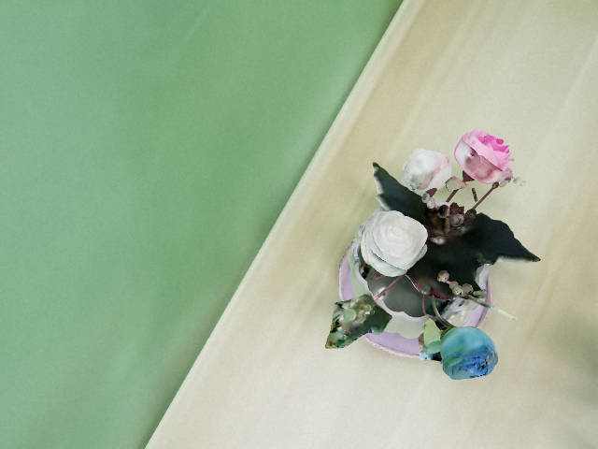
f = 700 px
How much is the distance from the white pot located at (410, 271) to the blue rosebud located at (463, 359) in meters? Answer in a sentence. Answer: Going straight from the white pot located at (410, 271) to the blue rosebud located at (463, 359) covers 0.067 m.
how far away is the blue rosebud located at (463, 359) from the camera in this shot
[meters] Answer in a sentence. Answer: The range from the camera to the blue rosebud located at (463, 359) is 0.372 m.
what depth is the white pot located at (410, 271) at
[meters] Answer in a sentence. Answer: By my estimate, the white pot located at (410, 271) is 0.419 m from the camera.
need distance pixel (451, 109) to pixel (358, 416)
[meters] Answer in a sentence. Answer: Taking depth into account, pixel (451, 109) and pixel (358, 416) are 0.259 m apart.
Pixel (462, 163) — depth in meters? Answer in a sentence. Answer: From the lens, pixel (462, 163) is about 0.442 m away.
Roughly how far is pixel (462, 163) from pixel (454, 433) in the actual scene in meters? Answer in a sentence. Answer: distance from pixel (462, 163) to pixel (454, 433) is roughly 0.202 m
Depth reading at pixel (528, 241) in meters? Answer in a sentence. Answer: From the viewpoint of this photo, pixel (528, 241) is 0.544 m away.
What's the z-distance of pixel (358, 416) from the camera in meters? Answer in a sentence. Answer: Pixel (358, 416) is at a depth of 0.519 m.
